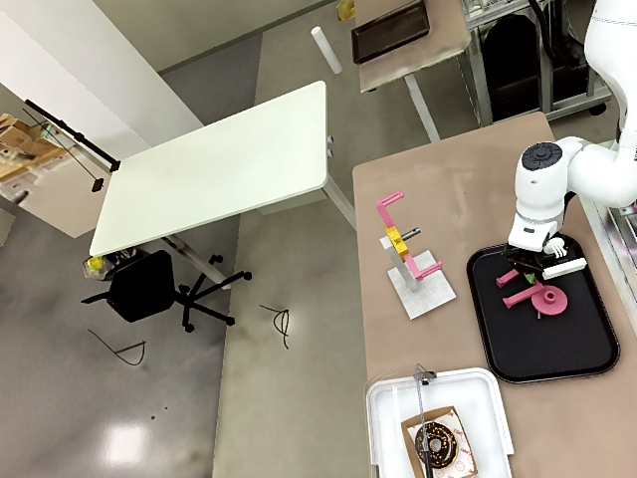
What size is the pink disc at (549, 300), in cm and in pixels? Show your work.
True size: about 7.5 cm
Edge pixels: (539, 311), (561, 289)
Size in pixels = sqrt((561 - 539)^2 + (311 - 289)^2) = 31 px
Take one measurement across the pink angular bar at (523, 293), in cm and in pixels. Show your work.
True size: about 9.4 cm
Edge pixels: (506, 306), (540, 282)
Size in pixels = sqrt((540 - 506)^2 + (306 - 282)^2) = 42 px
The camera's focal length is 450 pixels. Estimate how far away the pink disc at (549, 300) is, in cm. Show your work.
Distance = focal length * true size / size in pixels = 450 * 7.5 / 31 = 108.9 cm
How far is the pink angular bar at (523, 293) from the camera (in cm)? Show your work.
Distance = focal length * true size / size in pixels = 450 * 9.4 / 42 = 100.7 cm
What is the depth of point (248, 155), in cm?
177.8
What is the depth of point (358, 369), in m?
2.11
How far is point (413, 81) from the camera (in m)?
1.81
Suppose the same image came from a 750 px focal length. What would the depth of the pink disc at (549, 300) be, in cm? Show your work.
Distance = focal length * true size / size in pixels = 750 * 7.5 / 31 = 181.5 cm
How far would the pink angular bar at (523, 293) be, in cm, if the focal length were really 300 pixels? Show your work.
Distance = focal length * true size / size in pixels = 300 * 9.4 / 42 = 67.1 cm
